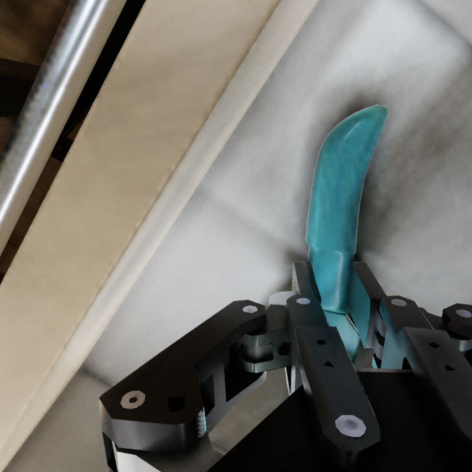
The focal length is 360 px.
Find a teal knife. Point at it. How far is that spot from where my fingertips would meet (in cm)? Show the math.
Where the fingertips would meet: at (327, 282), depth ≈ 16.9 cm
Teal knife: at (348, 180), depth ≈ 14.8 cm
Ahead = object depth − fingertip depth = 14.8 − 16.9 = -2.1 cm
Right of the fingertips ≈ 0.4 cm
Down from the fingertips ≈ -4.4 cm
Distance = √(ahead² + right² + down²) = √((-2.1)² + 0.4² + (-4.4)²) = 4.9 cm
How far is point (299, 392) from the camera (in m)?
0.088
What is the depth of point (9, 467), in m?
0.148
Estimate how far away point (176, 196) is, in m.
0.101
